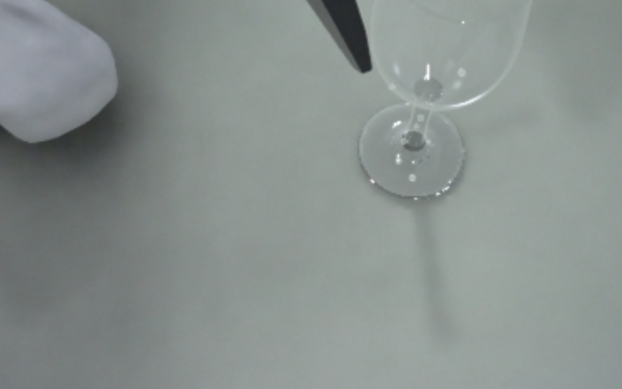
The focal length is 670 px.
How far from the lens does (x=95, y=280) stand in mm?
319

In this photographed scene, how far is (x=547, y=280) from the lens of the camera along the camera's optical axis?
1.040 ft

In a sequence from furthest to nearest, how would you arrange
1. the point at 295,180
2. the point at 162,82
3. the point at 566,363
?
the point at 162,82 > the point at 295,180 > the point at 566,363

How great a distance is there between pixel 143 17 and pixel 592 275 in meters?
0.275

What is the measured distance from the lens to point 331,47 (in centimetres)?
37.0

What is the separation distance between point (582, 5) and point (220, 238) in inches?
9.74

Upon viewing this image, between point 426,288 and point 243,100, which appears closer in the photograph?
point 426,288

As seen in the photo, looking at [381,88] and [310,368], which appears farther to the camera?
[381,88]

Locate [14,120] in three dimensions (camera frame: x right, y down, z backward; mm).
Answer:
(-129, -32, -297)

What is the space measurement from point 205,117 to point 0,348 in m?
0.144

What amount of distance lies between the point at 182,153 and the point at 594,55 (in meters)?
0.233

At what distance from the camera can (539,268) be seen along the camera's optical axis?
31.9 cm

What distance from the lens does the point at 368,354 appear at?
0.304 metres

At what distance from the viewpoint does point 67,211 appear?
33.3cm

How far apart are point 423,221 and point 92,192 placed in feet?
0.538

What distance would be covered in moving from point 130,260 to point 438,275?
0.479 feet

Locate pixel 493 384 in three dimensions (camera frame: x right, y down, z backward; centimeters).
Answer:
(8.2, 8.5, -29.8)

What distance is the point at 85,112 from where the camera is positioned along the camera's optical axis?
31.7 centimetres

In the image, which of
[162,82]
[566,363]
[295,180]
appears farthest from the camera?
[162,82]

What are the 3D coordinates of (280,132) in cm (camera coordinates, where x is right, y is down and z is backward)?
(-1.6, -3.3, -34.9)

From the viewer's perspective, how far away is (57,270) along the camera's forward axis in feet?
1.053

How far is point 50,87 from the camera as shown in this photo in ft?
0.999

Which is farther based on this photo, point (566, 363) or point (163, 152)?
point (163, 152)
